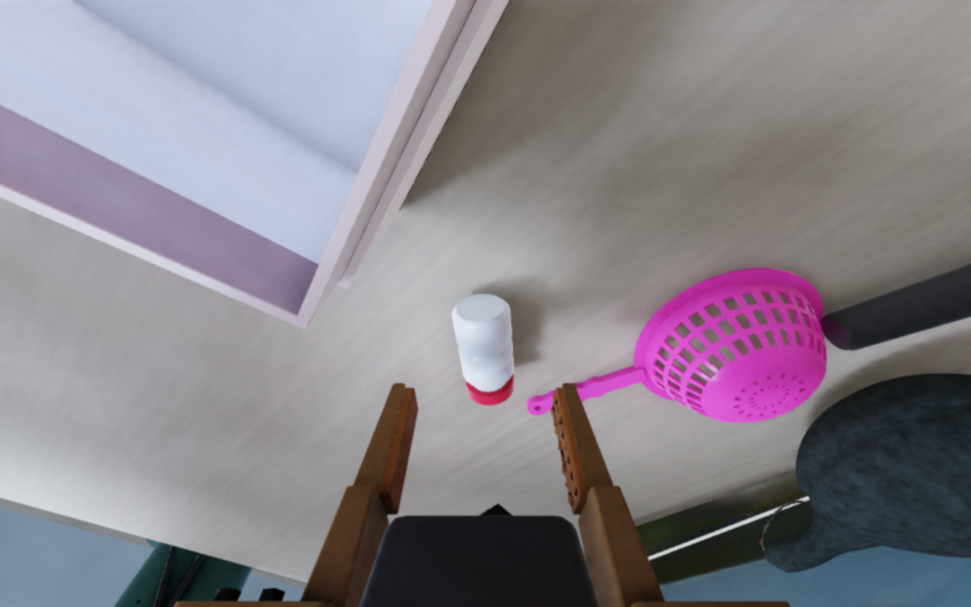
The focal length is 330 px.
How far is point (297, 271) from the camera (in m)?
0.061
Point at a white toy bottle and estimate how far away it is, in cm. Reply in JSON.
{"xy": [485, 339], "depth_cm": 11.8}
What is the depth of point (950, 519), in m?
0.117
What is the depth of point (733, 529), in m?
0.203
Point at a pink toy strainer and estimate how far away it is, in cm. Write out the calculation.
Position in the image: (723, 395)
Edge pixels: (700, 281), (700, 413)
Size in pixels = 413 - 281 = 132 px
True size ~ 5.4 cm
Depth = focal length * true size / size in pixels = 330 * 5.4 / 132 = 13.5 cm
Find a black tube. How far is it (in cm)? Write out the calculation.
Position in the image: (944, 296)
Edge pixels: (894, 290), (909, 334)
Size in pixels = sqrt((909 - 894)**2 + (334 - 290)**2) = 46 px
True size ~ 1.7 cm
Depth = focal length * true size / size in pixels = 330 * 1.7 / 46 = 12.2 cm
